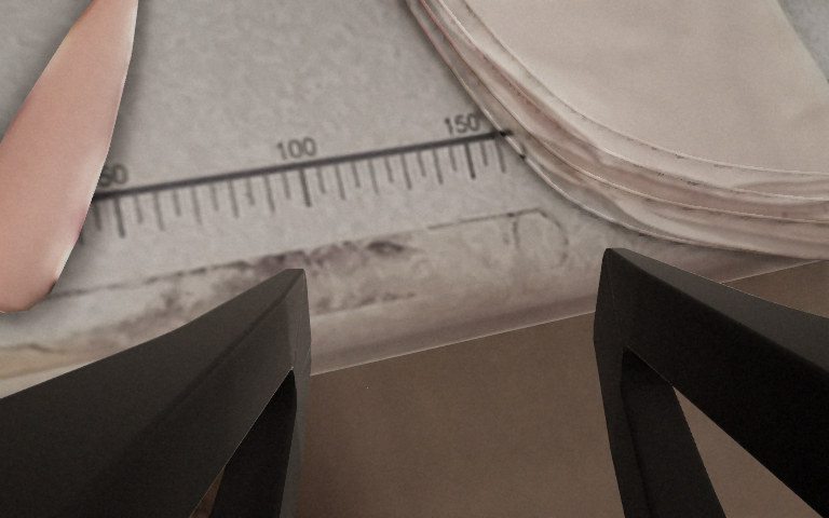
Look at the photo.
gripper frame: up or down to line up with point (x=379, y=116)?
Down.
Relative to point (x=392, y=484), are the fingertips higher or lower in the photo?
Higher.
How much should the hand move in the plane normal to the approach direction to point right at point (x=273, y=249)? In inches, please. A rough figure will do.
Left by 2 inches, down by 2 inches.
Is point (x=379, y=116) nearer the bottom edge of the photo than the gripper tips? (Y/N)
N.
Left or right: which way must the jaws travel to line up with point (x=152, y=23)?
Left.
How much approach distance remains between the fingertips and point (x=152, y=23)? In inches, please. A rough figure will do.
5 inches.
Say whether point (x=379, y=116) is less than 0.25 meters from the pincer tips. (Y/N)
Y.
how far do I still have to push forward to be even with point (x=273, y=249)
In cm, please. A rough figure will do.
11 centimeters.
